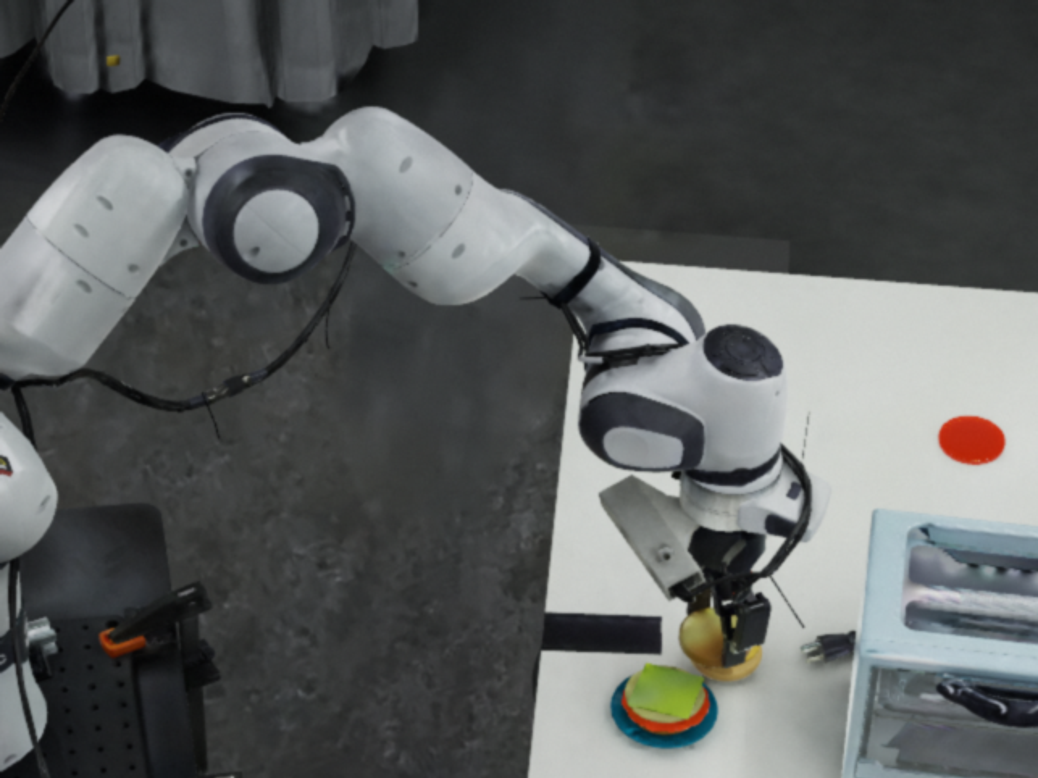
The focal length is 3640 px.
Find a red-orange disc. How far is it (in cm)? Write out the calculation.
Pixel: (980, 444)
Edge pixels: (939, 432), (1004, 448)
Size in the image = sqrt((1004 - 939)^2 + (448 - 432)^2) = 67 px
True size: about 6.6 cm
Depth = focal length * true size / size in the image = 3640 * 6.6 / 67 = 358.6 cm
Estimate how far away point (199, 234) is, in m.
2.952
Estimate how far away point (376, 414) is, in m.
4.753
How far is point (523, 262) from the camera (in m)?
3.080
